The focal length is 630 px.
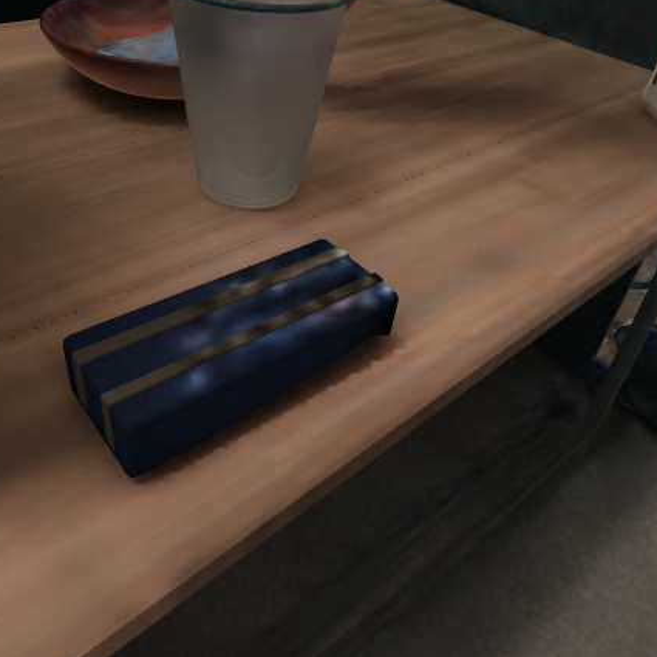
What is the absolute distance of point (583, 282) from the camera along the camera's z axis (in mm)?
374

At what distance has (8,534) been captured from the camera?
218 mm

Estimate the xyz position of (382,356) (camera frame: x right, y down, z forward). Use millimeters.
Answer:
(26, 13, 307)

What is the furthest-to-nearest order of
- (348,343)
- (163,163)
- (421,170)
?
(421,170)
(163,163)
(348,343)

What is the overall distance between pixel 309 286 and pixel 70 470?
0.125m

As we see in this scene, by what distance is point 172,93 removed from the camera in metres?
0.459

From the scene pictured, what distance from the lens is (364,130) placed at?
497mm

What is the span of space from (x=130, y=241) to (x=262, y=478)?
171 millimetres

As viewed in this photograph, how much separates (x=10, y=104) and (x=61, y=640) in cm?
41.0

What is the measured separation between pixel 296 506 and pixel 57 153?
304 millimetres

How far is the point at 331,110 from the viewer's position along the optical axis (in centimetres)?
52.0

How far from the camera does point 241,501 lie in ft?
0.786

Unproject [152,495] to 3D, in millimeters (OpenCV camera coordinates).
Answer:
(-65, 62, 236)

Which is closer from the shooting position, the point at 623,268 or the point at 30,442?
the point at 30,442

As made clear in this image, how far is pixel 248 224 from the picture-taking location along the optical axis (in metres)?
0.377

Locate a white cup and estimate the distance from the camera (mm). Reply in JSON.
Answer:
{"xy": [285, 20], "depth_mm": 302}

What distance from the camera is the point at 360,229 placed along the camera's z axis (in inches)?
15.27

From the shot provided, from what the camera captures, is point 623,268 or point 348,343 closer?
point 348,343
